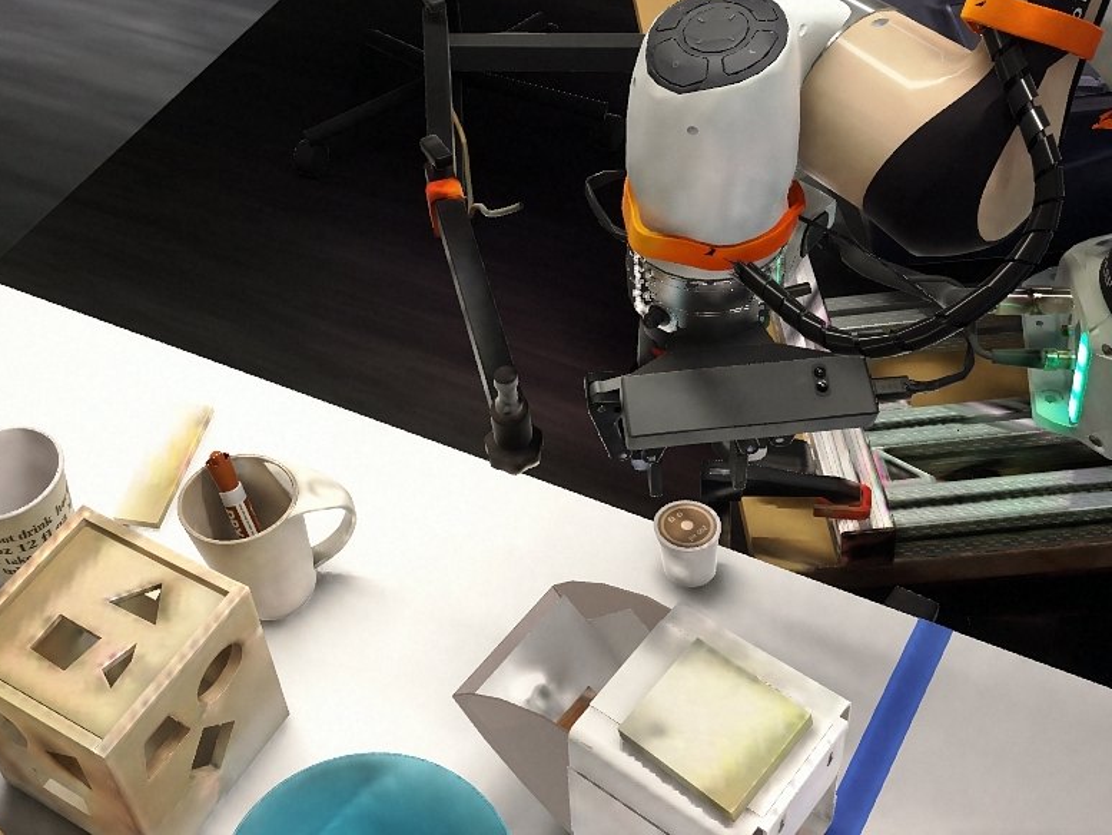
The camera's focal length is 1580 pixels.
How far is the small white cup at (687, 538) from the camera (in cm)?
110.2
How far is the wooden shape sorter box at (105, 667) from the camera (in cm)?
104.6
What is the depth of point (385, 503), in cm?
121.2
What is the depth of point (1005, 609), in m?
1.215
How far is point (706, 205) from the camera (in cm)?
80.7
